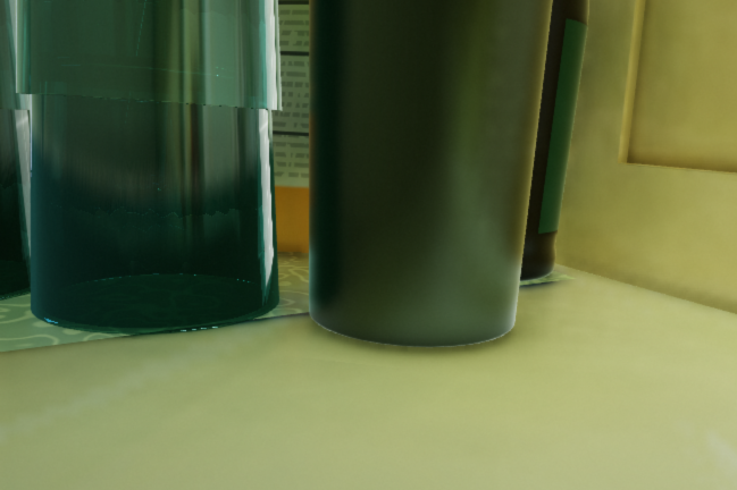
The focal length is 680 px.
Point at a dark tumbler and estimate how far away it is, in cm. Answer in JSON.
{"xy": [455, 192], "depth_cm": 19.4}
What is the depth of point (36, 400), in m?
0.153
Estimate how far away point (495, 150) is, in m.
0.196
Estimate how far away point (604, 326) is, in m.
0.244
